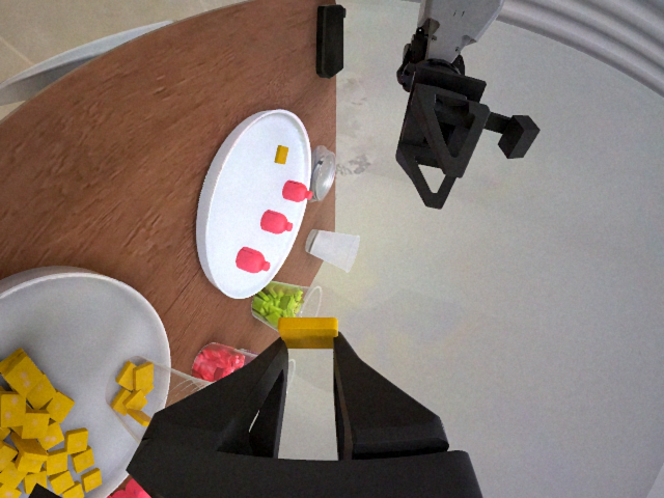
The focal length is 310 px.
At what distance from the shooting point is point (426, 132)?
22.3 cm

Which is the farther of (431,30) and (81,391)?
(431,30)

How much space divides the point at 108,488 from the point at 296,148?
467 millimetres

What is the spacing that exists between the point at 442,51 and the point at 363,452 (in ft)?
1.209

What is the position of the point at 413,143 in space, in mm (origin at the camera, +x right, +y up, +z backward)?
(79, 102, -283)

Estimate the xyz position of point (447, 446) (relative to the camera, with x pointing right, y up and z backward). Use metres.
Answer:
(0.024, -0.040, -0.052)

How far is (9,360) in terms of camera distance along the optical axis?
4.09 inches

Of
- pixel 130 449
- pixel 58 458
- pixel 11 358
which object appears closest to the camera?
pixel 11 358

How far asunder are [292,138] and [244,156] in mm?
107

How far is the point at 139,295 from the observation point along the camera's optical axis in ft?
0.654

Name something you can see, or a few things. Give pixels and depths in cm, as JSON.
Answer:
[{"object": "white container", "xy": [346, 245], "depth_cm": 57.9}, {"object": "small pink bottle", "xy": [246, 257], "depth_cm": 34.9}]

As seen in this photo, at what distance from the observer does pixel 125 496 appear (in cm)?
21.4

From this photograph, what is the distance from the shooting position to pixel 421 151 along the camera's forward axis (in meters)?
0.279

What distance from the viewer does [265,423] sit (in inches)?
4.03

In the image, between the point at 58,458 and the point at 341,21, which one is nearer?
the point at 58,458

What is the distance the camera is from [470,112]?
220 mm

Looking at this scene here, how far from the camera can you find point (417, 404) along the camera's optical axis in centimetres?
6.2

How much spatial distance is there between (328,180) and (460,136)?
32.7 centimetres
